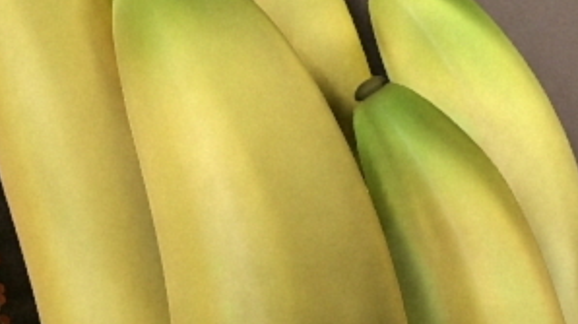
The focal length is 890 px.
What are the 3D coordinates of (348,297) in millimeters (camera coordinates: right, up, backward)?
(9, -21, -136)

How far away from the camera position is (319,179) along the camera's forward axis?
141 mm

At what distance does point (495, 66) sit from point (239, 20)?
57 mm

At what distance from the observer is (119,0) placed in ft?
0.528

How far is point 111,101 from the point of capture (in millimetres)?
169

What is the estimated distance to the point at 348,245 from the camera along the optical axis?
138 millimetres

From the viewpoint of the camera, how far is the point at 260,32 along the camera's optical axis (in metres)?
0.151

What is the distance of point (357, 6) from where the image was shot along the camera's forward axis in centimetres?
23.6

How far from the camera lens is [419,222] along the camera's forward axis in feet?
0.507

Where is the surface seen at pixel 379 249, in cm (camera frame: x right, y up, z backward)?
(1.4, -1.4, -14.0)

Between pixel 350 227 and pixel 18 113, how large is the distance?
2.76 inches

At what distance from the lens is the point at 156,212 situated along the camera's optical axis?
15.2 cm

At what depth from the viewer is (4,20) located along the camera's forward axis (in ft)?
0.572

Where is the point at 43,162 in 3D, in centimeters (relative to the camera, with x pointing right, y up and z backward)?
(-4.5, 0.0, -16.8)
